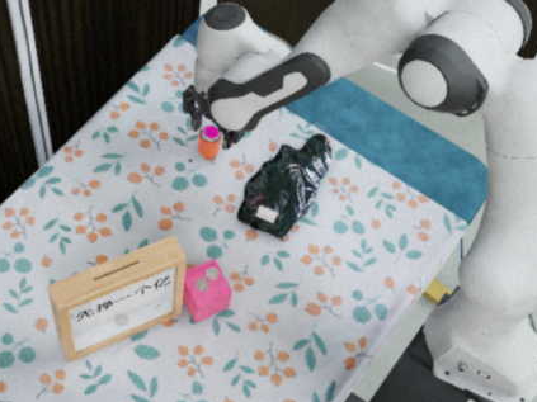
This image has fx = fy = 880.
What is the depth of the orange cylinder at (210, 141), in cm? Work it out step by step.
Physical size ≈ 6.5 cm
Edges: (210, 125), (210, 156)
Size in the image = 156 - 125 = 31 px
Distance from the camera = focal length · physical size / size in the image = 880 · 6.5 / 31 = 184.5 cm
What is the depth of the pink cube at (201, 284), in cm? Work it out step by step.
Physical size ≈ 9.5 cm
Edges: (193, 267), (216, 313)
Size in the image = √((216 - 193)² + (313 - 267)²) = 51 px
Distance from the camera = focal length · physical size / size in the image = 880 · 9.5 / 51 = 163.9 cm
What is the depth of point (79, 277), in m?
1.388
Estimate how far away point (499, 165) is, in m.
1.187
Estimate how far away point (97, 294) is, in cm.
137.4
